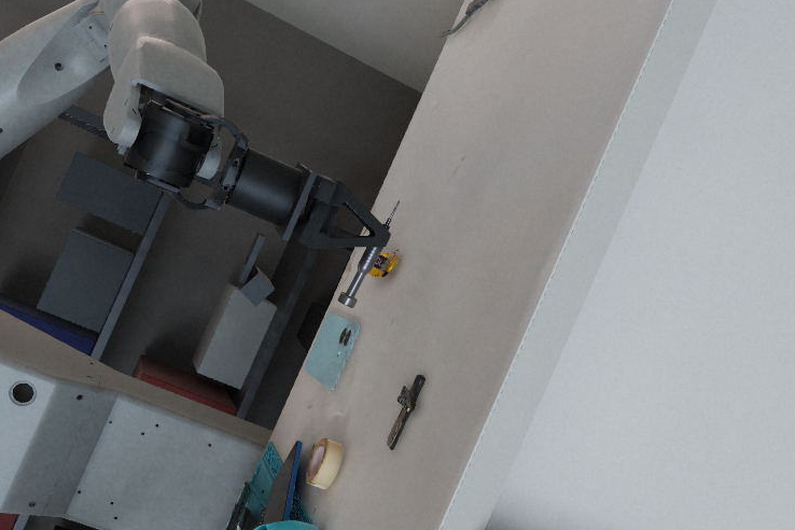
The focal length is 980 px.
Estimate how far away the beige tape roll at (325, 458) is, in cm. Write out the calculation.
Physical span ~ 4.6 cm
Edge pixels: (315, 486), (332, 441)
Apparent span = sqrt((332 - 315)**2 + (486 - 441)**2) = 48 px
Depth = focal length * physical span / apparent span = 980 * 4.6 / 48 = 93.9 cm
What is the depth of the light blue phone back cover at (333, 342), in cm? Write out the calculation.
Physical span ~ 8.0 cm
Edge pixels: (317, 381), (345, 317)
Apparent span = sqrt((345 - 317)**2 + (381 - 317)**2) = 70 px
Depth = focal length * physical span / apparent span = 980 * 8.0 / 70 = 112.0 cm
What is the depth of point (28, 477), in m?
1.232
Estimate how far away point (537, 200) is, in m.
0.757
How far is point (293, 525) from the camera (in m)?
0.895
